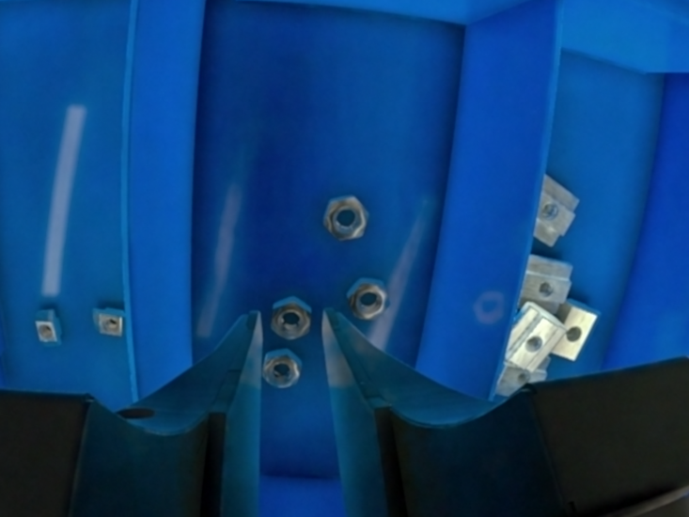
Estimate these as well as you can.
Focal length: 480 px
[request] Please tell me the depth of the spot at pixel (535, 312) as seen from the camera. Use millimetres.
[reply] 150mm
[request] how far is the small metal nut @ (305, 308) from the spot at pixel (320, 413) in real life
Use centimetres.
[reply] 4.6cm
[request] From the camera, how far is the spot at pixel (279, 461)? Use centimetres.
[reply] 17.9cm
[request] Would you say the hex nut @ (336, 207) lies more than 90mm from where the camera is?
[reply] yes
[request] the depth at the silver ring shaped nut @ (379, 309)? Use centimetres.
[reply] 15.6cm
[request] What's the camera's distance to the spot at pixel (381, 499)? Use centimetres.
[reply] 6.7cm
